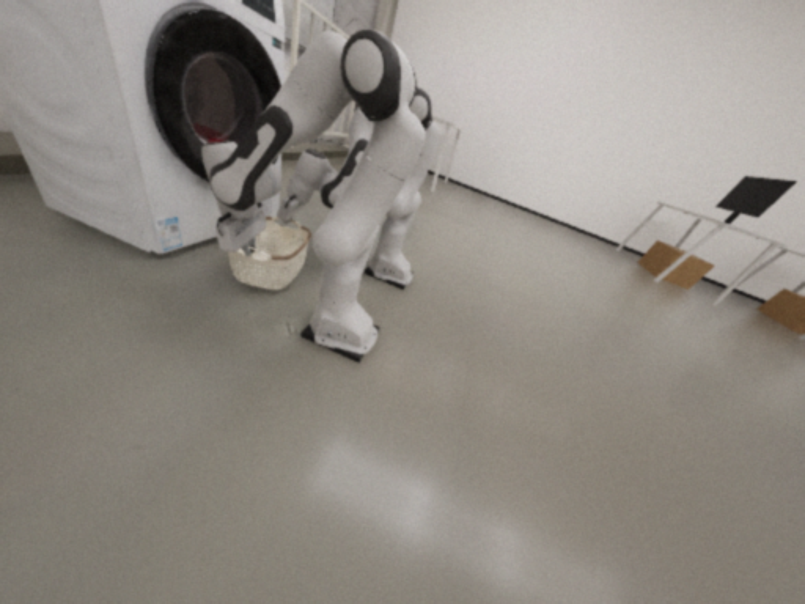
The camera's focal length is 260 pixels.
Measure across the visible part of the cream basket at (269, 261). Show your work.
True size ≈ 32.4 cm
Edges: (242, 283), (303, 226)
Apparent size = √((303 - 242)² + (283 - 226)²) = 83 px
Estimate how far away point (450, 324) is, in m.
1.112
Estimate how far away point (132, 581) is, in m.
0.374
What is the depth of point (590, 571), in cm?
54.9
